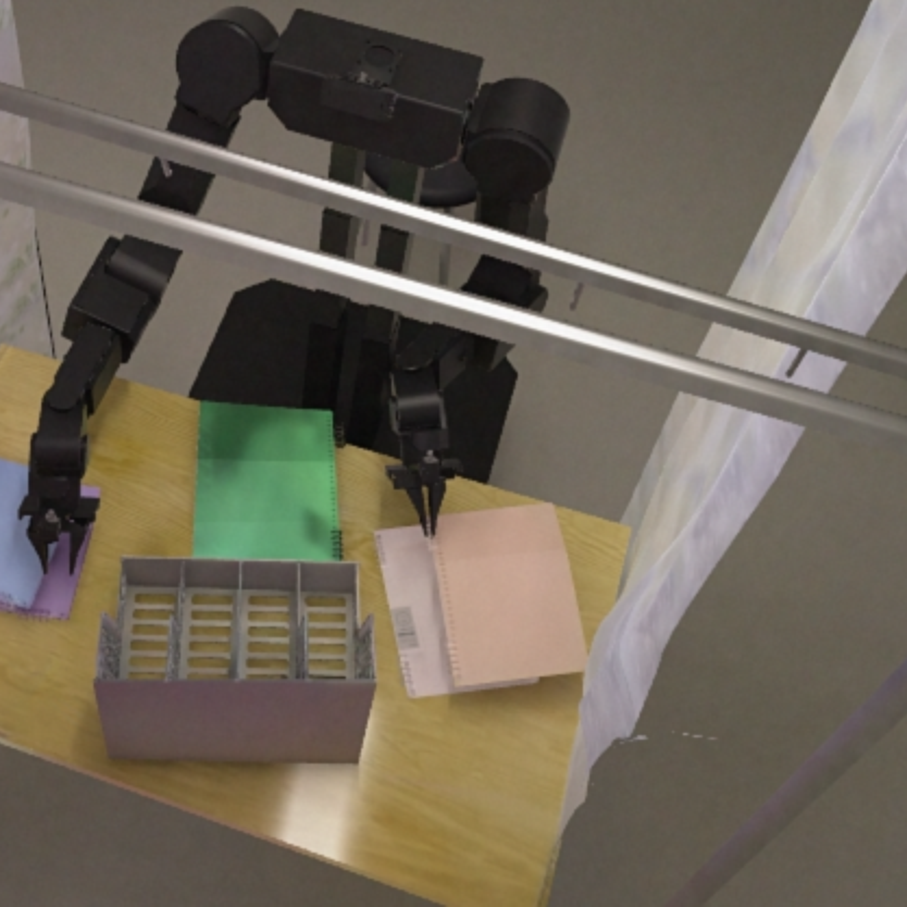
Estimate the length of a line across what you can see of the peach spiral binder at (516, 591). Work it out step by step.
Physical size ~ 18.0 cm
Edge pixels: (442, 604), (571, 582)
Apparent size = sqrt((571 - 442)**2 + (604 - 582)**2) = 131 px
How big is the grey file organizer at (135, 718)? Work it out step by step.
Physical size ~ 33.9 cm
Edge pixels: (95, 656), (376, 663)
Apparent size = sqrt((376 - 95)**2 + (663 - 656)**2) = 281 px
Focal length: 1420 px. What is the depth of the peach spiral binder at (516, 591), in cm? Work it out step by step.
Depth = focal length * physical size / apparent size = 1420 * 18.0 / 131 = 195.1 cm
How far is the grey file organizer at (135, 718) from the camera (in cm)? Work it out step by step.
Depth = focal length * physical size / apparent size = 1420 * 33.9 / 281 = 171.3 cm
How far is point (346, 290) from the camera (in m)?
0.749
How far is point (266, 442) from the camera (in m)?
2.130
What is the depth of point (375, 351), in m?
2.458
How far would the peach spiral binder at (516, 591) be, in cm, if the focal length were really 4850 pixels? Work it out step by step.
Depth = focal length * physical size / apparent size = 4850 * 18.0 / 131 = 666.4 cm
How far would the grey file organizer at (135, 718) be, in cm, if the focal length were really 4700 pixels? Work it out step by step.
Depth = focal length * physical size / apparent size = 4700 * 33.9 / 281 = 567.0 cm
